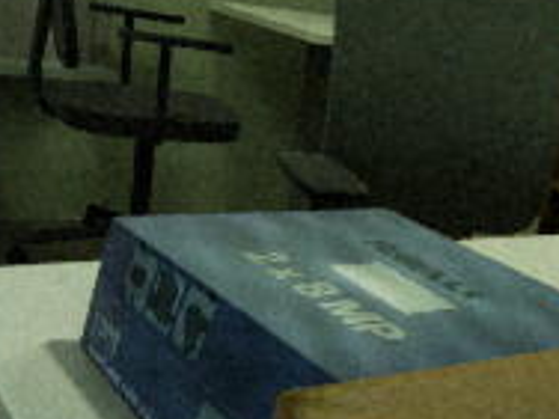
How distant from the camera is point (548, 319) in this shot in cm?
35.5

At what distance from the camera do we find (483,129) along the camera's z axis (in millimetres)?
1615

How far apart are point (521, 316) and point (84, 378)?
0.629 feet

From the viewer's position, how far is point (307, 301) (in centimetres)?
34.8

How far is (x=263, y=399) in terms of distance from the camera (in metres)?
0.315

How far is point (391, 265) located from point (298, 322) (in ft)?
0.278

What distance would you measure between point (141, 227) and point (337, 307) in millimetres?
110

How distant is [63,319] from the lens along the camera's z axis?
47.0cm

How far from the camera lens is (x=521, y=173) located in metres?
1.641

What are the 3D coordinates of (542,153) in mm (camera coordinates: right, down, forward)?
(487, -107, 1628)

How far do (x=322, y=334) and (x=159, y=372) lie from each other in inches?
3.37

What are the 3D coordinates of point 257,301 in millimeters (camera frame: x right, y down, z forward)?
(-7, 34, 343)

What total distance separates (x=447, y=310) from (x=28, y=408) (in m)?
0.173

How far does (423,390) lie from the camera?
264 mm

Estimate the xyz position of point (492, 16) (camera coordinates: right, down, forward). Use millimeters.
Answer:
(382, -349, 1598)

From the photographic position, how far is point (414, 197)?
5.380 ft

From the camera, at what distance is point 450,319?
34.5 centimetres
